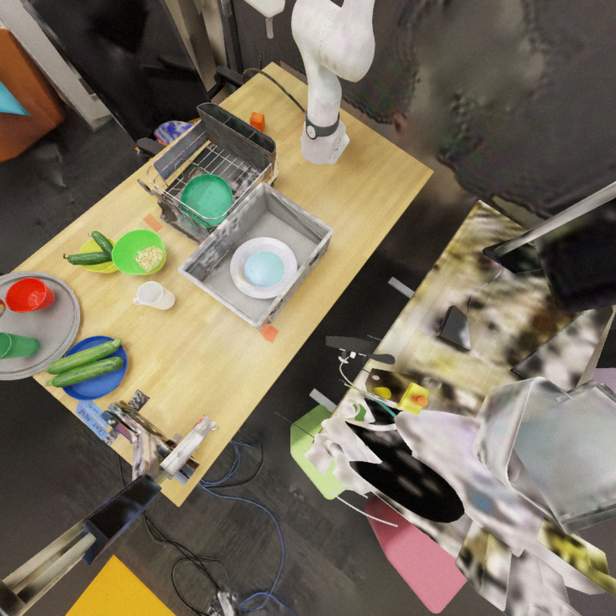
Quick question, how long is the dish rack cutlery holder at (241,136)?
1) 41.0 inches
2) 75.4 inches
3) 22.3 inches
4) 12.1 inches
4) 12.1 inches
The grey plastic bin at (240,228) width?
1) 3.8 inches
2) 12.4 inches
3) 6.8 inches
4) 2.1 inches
2) 12.4 inches
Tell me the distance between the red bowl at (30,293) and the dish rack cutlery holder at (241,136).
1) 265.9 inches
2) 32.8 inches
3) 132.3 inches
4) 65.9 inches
2) 32.8 inches
